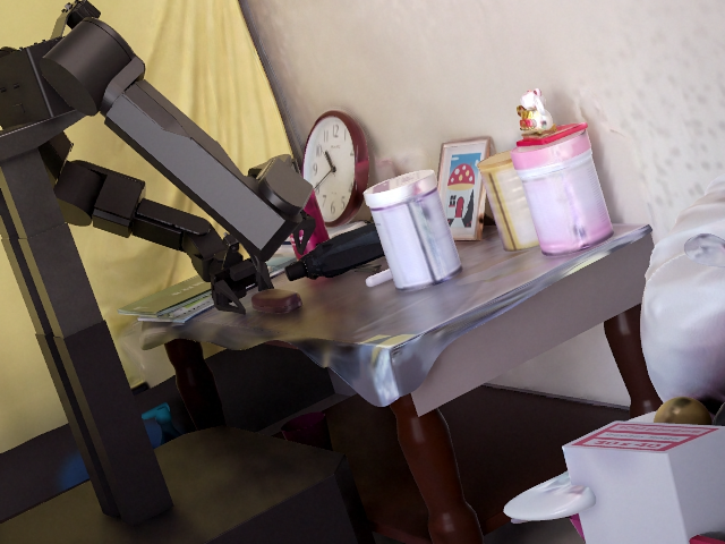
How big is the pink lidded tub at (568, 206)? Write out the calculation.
Physical size ≈ 15.4 cm
Opposite edges: (555, 164), (581, 250)
Size in the image = sqrt((581 - 555)^2 + (250 - 164)^2) = 90 px
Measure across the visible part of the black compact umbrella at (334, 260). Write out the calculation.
Physical size ≈ 7.5 cm
Opposite edges: (327, 240), (339, 275)
Size in the image = sqrt((339 - 327)^2 + (275 - 240)^2) = 37 px
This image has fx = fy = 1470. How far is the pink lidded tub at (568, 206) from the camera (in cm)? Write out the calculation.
Depth = focal length * physical size / size in the image = 1470 * 15.4 / 90 = 251.5 cm
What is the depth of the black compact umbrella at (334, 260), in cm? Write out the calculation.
Depth = focal length * physical size / size in the image = 1470 * 7.5 / 37 = 298.0 cm
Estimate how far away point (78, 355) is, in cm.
245.8
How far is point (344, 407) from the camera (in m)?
3.287
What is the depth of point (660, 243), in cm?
202.1
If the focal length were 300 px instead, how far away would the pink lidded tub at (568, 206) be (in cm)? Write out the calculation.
Depth = focal length * physical size / size in the image = 300 * 15.4 / 90 = 51.3 cm
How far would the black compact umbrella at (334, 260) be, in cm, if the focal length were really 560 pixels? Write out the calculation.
Depth = focal length * physical size / size in the image = 560 * 7.5 / 37 = 113.5 cm
